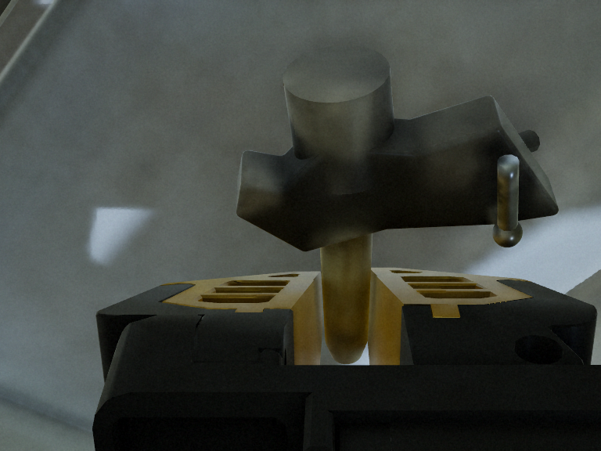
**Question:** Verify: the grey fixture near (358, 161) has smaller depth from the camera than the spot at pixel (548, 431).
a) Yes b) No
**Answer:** b

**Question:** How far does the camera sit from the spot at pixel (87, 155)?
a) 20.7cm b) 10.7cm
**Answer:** a

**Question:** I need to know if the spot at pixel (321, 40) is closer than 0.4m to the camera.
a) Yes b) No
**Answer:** a

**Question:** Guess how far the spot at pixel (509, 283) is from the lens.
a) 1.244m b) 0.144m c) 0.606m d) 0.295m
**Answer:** b

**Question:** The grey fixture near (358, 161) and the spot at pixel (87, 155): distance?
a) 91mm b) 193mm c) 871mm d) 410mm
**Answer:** a

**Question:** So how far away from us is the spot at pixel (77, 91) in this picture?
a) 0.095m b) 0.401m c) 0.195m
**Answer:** c

